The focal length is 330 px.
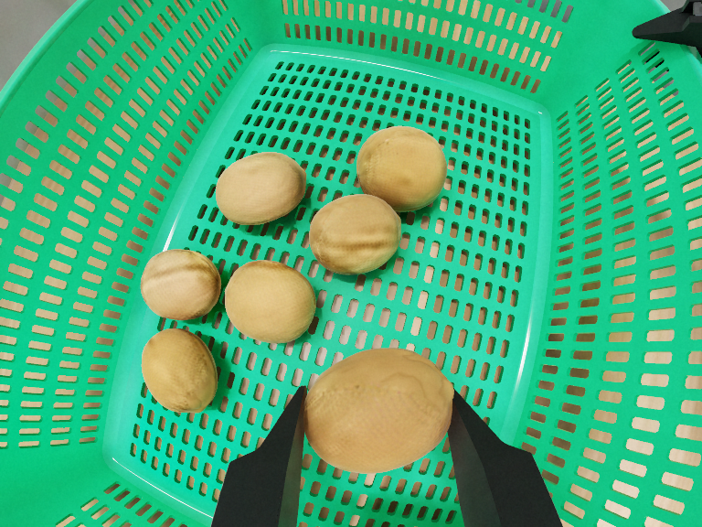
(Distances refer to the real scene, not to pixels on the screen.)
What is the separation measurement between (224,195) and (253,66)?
110 mm

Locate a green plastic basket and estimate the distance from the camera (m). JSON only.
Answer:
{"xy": [579, 53], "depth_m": 0.121}

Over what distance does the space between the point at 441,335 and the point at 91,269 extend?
0.153 meters

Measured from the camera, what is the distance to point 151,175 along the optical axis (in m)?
0.130

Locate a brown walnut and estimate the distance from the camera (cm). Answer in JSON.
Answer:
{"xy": [373, 401], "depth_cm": 7.2}

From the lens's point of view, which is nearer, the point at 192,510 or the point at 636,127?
the point at 636,127

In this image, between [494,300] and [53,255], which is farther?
[494,300]

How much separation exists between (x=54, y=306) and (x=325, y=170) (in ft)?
0.452

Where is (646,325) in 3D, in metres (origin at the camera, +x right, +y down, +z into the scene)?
(0.095, 0.020, 0.073)

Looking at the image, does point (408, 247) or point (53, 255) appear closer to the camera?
point (53, 255)

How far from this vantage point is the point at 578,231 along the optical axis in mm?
120

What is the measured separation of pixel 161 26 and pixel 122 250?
105 mm

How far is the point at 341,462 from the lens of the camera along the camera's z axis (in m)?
0.073

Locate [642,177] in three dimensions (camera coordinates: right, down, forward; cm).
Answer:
(11.0, -3.2, 8.6)

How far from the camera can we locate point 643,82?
0.084 meters

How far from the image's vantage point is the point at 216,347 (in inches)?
5.24

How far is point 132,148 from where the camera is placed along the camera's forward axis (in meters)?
0.115

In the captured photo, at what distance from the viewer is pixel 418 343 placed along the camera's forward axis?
0.435 ft

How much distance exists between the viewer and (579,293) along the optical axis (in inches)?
4.35
